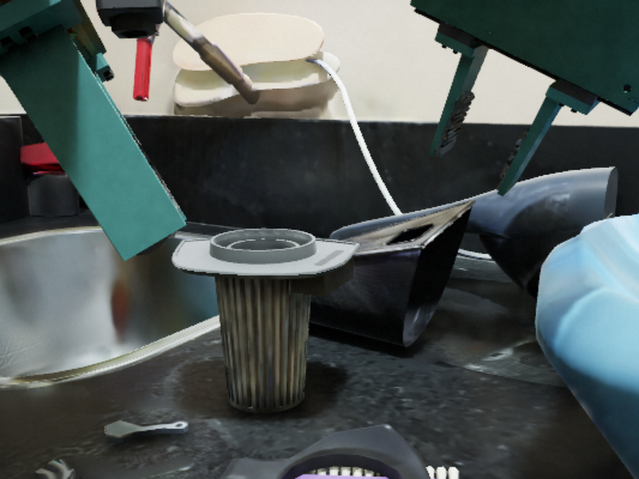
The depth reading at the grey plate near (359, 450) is 29.1 cm.
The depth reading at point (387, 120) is 78.1 cm.
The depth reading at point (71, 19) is 21.5 cm.
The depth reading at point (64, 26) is 21.7 cm.
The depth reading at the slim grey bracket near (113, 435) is 35.2 cm.
